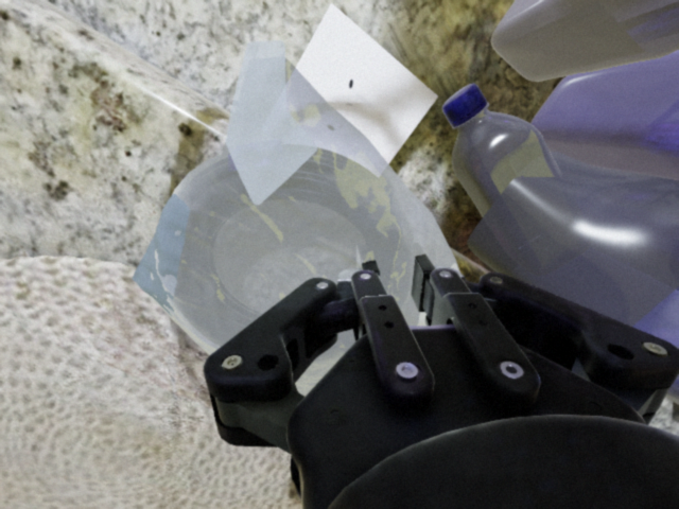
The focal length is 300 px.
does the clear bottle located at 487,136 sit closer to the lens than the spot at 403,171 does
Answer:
yep
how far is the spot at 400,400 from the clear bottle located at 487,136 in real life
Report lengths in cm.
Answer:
approx. 23.5 centimeters
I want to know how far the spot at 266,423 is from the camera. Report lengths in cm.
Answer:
approx. 7.7 centimeters
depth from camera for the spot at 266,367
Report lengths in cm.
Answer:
approx. 8.3 centimeters
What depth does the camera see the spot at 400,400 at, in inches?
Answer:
approx. 2.7 inches
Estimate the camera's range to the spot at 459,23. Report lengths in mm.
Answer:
approx. 252 millimeters
